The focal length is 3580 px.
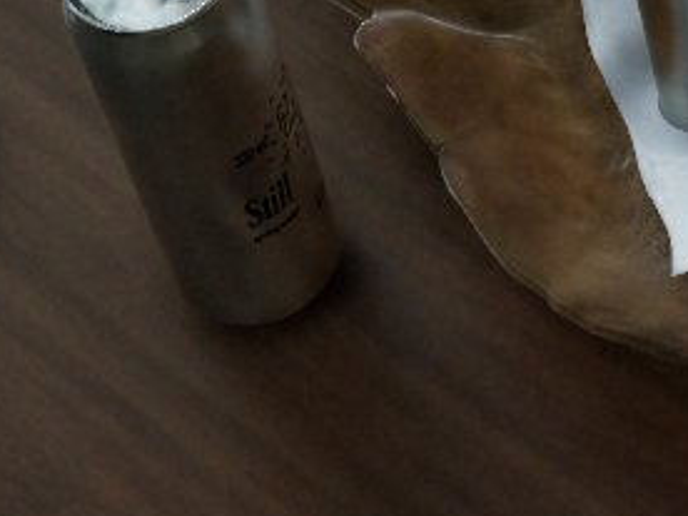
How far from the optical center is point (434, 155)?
1154mm

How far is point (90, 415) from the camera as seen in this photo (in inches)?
44.20

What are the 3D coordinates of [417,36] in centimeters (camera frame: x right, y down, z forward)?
(2.3, -7.0, 112.7)

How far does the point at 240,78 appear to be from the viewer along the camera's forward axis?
103.1cm

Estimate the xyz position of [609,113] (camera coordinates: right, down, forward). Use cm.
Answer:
(8.4, -4.6, 113.4)

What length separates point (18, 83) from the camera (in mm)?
1204

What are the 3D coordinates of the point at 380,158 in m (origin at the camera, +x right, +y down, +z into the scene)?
(0.012, -0.032, 1.158)

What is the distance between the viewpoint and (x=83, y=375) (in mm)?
1132

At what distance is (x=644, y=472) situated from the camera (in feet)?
3.52

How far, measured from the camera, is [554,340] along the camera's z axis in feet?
3.63

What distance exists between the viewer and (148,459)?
43.67 inches

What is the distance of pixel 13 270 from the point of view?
1.16 metres
